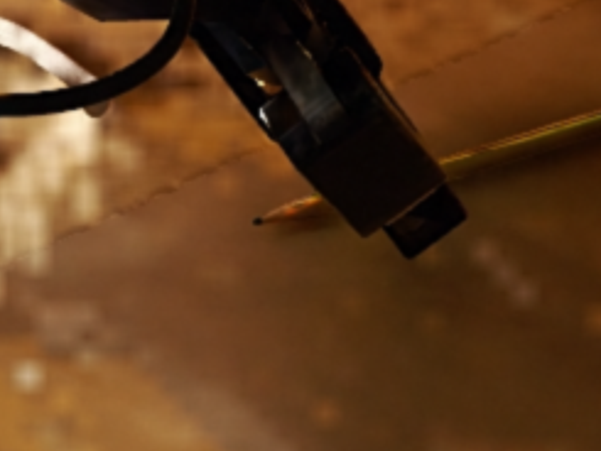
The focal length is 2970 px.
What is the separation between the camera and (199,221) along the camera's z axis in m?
0.824

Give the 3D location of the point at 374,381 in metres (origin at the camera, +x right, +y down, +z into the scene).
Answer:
(0.019, 0.041, 0.775)

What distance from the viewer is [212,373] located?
0.779 metres

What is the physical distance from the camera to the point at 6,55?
88.2cm

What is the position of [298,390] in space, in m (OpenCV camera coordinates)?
(-0.001, 0.043, 0.773)

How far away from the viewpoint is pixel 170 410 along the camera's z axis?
77.0cm

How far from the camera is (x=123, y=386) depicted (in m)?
0.777

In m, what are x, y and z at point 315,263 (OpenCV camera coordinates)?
(0.004, 0.010, 0.809)

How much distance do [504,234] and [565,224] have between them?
0.057 ft

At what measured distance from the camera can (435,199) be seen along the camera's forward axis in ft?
2.582

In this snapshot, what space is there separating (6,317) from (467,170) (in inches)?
5.36

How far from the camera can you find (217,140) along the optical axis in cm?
84.9

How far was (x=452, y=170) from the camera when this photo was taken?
2.719 feet

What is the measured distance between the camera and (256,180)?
2.742 feet
